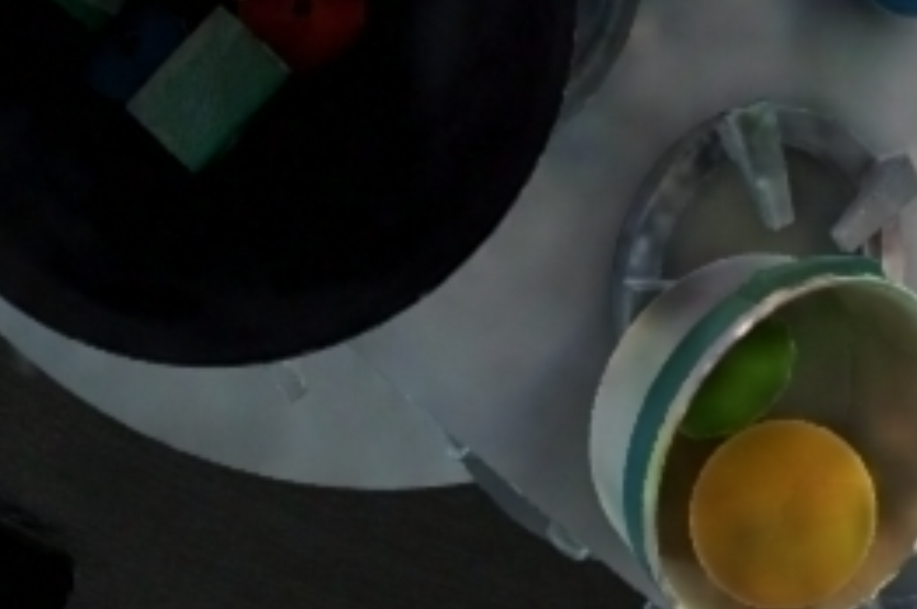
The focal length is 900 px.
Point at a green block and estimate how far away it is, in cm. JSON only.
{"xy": [225, 99], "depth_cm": 22.6}
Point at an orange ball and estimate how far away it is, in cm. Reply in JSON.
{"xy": [810, 491], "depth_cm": 25.4}
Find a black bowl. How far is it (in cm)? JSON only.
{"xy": [85, 176], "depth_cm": 24.9}
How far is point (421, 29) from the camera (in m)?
0.25
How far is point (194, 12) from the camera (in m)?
0.25
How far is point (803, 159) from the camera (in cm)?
32.0
